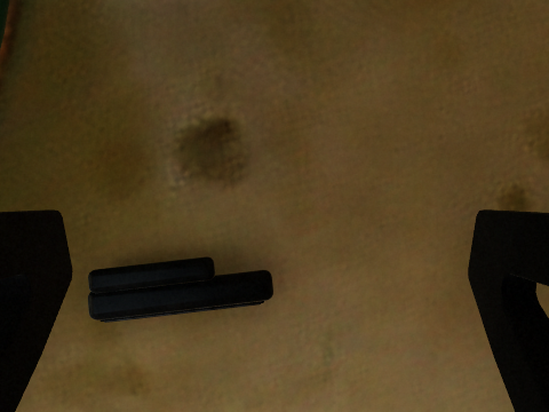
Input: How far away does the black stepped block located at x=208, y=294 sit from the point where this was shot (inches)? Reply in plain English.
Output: From where the picture was taken, the black stepped block located at x=208, y=294 is about 5.0 in away.
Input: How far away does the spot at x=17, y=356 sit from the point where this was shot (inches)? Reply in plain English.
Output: From where the picture was taken, the spot at x=17, y=356 is about 3.1 in away.
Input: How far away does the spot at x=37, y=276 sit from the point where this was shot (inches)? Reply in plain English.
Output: From where the picture was taken, the spot at x=37, y=276 is about 3.4 in away.
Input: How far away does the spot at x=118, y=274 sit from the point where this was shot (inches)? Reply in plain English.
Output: From where the picture was taken, the spot at x=118, y=274 is about 4.9 in away.
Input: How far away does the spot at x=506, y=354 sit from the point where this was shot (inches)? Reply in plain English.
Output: From where the picture was taken, the spot at x=506, y=354 is about 3.1 in away.
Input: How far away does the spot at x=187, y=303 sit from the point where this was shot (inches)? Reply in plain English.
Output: From where the picture was taken, the spot at x=187, y=303 is about 5.0 in away.
